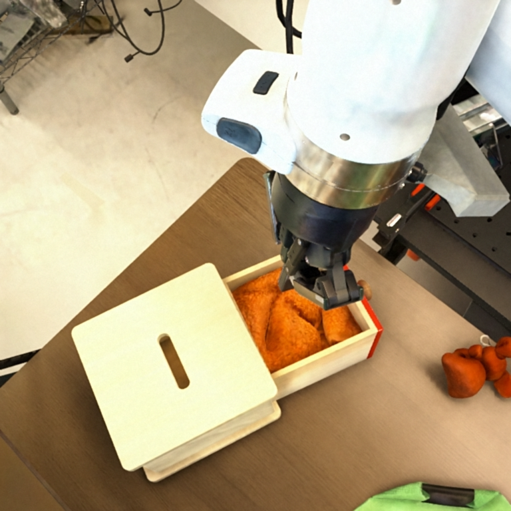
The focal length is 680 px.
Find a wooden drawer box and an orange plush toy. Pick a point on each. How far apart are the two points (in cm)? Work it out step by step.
Wooden drawer box: pixel (146, 368), depth ≈ 62.3 cm
Orange plush toy: pixel (471, 370), depth ≈ 66.0 cm
Offset in the image plane ≈ 31.1 cm
Depth offset = 66.0 − 62.3 = 3.7 cm
Straight-line distance = √(offset in the image plane² + depth offset²) = √(31.1² + 3.7²) = 31.3 cm
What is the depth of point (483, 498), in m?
0.64
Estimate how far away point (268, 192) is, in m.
0.54
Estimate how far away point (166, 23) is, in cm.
188.2
